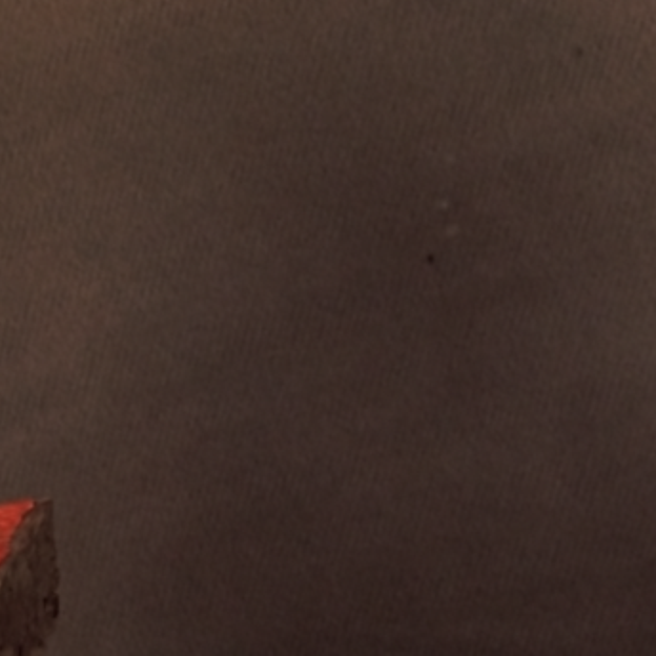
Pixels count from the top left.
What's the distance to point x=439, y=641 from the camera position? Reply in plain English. Looks like 200 millimeters.
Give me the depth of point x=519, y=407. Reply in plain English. Estimated at 190 millimeters.
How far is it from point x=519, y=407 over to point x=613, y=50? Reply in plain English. Around 56 millimeters.
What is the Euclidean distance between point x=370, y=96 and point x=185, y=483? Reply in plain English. approx 68 millimeters
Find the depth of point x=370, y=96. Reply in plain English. 182 millimeters from the camera.
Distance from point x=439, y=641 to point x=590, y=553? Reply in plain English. Just about 28 millimeters.
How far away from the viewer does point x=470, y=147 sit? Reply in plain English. 183 millimeters.
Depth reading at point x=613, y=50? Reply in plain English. Estimated at 177 millimeters.
